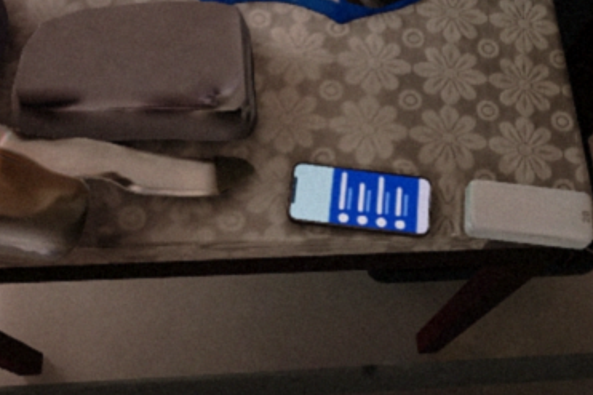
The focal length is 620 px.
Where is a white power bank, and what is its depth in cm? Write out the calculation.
Position in the image: (497, 219)
Endpoints: (465, 207), (592, 222)
Size in the image = √((592 − 465)² + (222 − 207)²) = 128 px
Actual size ≈ 15.2 cm
Depth = focal length × actual size / size in the image = 620 × 15.2 / 128 = 73.6 cm
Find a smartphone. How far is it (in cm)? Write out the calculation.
Position in the image: (382, 191)
Endpoints: (289, 191), (431, 208)
Size in the image = √((431 − 289)² + (208 − 191)²) = 143 px
Actual size ≈ 16.7 cm
Depth = focal length × actual size / size in the image = 620 × 16.7 / 143 = 72.4 cm
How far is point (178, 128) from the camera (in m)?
0.710
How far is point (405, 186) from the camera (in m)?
0.741
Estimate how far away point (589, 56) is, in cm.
103.2
